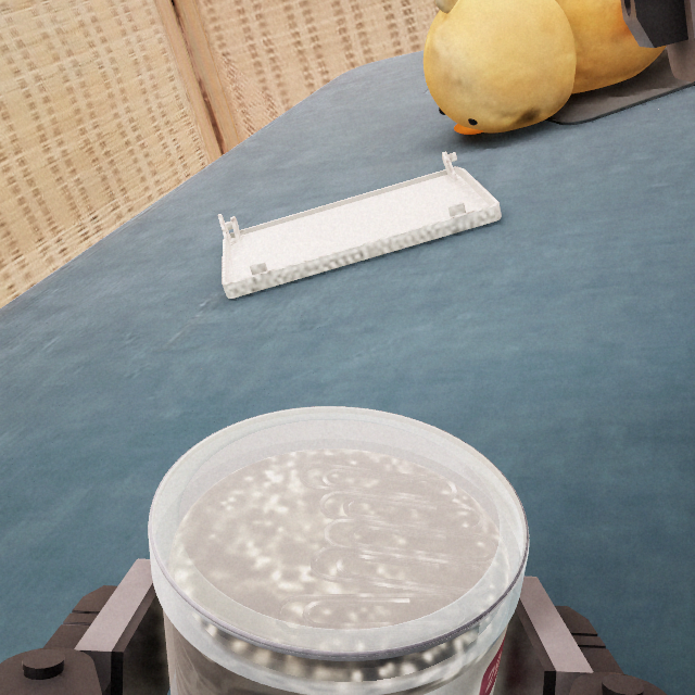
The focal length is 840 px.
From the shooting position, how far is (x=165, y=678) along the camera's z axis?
140 millimetres

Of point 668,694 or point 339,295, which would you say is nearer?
point 668,694

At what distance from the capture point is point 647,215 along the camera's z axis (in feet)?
1.208

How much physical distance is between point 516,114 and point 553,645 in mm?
448

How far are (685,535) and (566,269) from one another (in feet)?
0.536

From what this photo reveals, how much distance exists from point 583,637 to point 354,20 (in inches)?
41.14

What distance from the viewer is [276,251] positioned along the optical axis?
17.69 inches

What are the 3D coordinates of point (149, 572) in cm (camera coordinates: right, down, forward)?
(-3.3, 3.7, 13.8)

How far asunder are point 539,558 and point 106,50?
95.0cm

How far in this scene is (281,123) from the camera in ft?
2.549

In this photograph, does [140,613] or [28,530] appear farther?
[28,530]

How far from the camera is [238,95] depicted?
3.763 ft

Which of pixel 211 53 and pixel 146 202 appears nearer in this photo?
pixel 146 202

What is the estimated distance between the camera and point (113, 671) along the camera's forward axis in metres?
0.111

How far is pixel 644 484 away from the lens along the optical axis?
217 mm

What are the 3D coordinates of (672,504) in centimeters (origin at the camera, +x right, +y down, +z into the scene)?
(8.1, 3.9, 20.8)

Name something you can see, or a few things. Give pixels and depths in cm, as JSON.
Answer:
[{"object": "white tray", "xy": [250, 251], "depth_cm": 46.2}]

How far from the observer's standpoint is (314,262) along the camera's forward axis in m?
0.407
